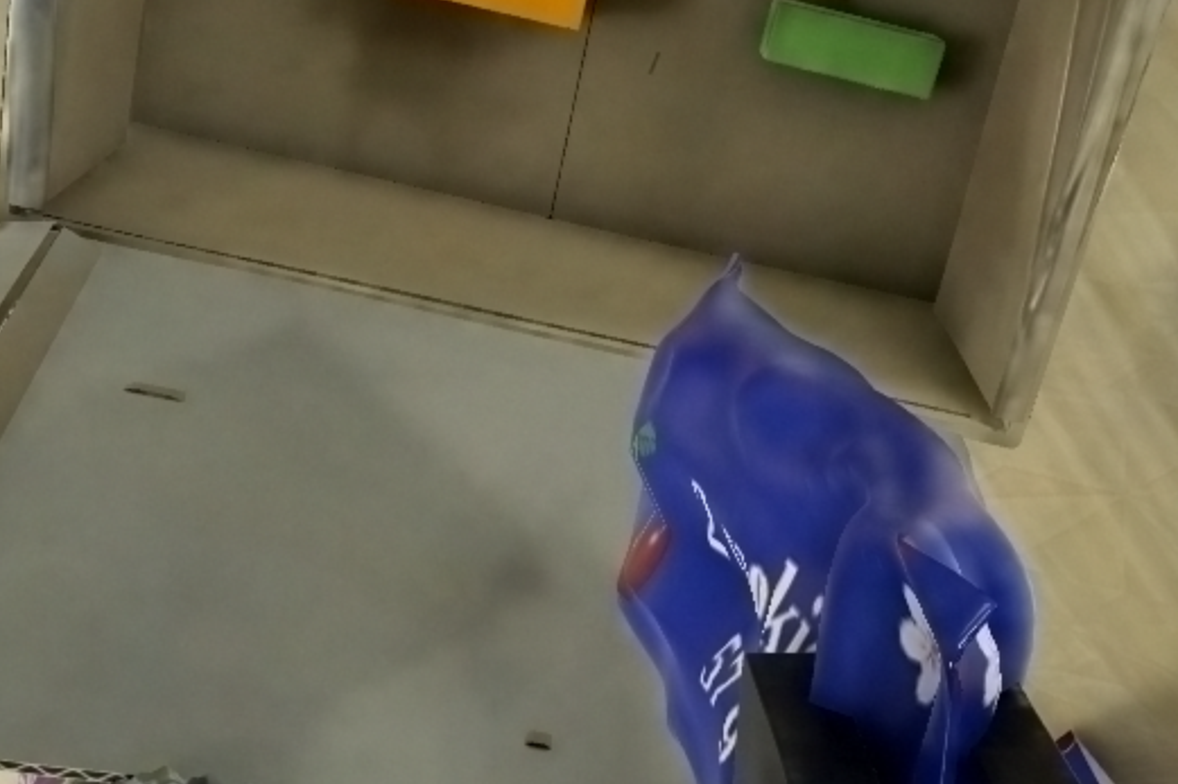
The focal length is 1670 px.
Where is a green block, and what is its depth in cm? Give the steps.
Location: (835, 32)
Edge pixels: (766, 27), (938, 69)
Size in the image = √((938 − 766)² + (69 − 27)²) = 177 px
Actual size ≈ 4.6 cm
Depth = focal length × actual size / size in the image = 1670 × 4.6 / 177 = 43.4 cm
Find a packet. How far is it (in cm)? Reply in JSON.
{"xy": [867, 538], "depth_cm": 14.1}
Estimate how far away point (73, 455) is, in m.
0.31
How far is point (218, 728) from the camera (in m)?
0.27
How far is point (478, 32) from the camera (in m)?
0.45
